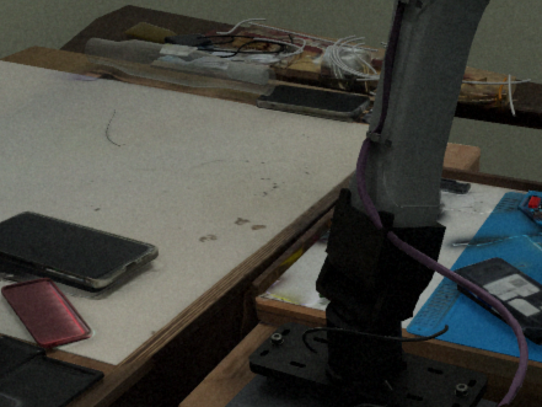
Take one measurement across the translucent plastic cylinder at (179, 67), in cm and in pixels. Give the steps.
True size ~ 5.5 cm
Endpoints: (177, 84), (183, 48)
Apparent size = sqrt((183 - 177)**2 + (84 - 48)**2) = 36 px
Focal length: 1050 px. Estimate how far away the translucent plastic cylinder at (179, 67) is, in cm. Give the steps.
Distance from the camera = focal length * true size / apparent size = 1050 * 5.5 / 36 = 160.4 cm
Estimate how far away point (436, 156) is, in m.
0.81
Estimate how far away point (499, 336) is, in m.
1.00
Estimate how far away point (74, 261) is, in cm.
106.5
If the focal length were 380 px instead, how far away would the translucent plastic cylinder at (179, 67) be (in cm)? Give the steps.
Distance from the camera = focal length * true size / apparent size = 380 * 5.5 / 36 = 58.1 cm
